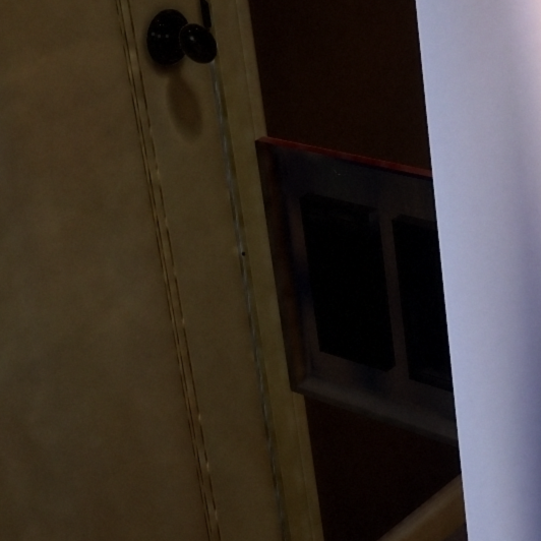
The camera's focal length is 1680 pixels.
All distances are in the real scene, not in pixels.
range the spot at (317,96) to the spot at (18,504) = 0.6m
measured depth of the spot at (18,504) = 1.9m
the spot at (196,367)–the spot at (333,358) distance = 1.4m
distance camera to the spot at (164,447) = 2.1m
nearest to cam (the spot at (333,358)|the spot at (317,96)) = the spot at (333,358)
